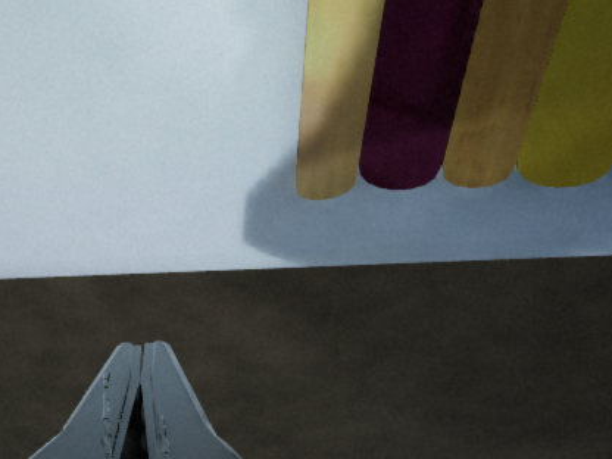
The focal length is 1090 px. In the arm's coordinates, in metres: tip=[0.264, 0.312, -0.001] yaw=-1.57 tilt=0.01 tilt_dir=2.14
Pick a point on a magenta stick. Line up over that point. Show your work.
Magenta stick: at (422, 33)
Where the gripper would land: (147, 143)
Error right in the picture ≈ 0.037 m
Error up in the picture ≈ 0.024 m
Picture right, in the arm's axes = (cos(yaw), sin(yaw)) = (cos(-1.57), sin(-1.57)) = (0.001, -1.000)
Picture up, in the arm's axes = (-sin(yaw), cos(yaw)) = (1.000, 0.001)
Move = error right × picture right + error up × picture up = 0.037 × (0.001, -1.000) + 0.024 × (1.000, 0.001) = (0.024, -0.037) m
Goal = tip + move = (0.264, 0.312) + (0.024, -0.037) = (0.288, 0.275) m
Distance to move = √(0.024² + (-0.037)²) = 0.044 m
Lined up before moving (within 0.02 m)? 0.044 ≥ 0.02, so no
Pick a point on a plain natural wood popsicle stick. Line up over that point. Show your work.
Plain natural wood popsicle stick: at (508, 84)
Where the gripper would land: (147, 143)
Error right in the picture ≈ 0.050 m
Error up in the picture ≈ 0.015 m
Picture right, in the arm's axes = (cos(yaw), sin(yaw)) = (cos(-1.57), sin(-1.57)) = (0.001, -1.000)
Picture up, in the arm's axes = (-sin(yaw), cos(yaw)) = (1.000, 0.001)
Move = error right × picture right + error up × picture up = 0.050 × (0.001, -1.000) + 0.015 × (1.000, 0.001) = (0.015, -0.050) m
Goal = tip + move = (0.264, 0.312) + (0.015, -0.050) = (0.279, 0.262) m
Distance to move = √(0.015² + (-0.050)²) = 0.052 m
Lined up before moving (within 0.02 m)? 0.052 ≥ 0.02, so no
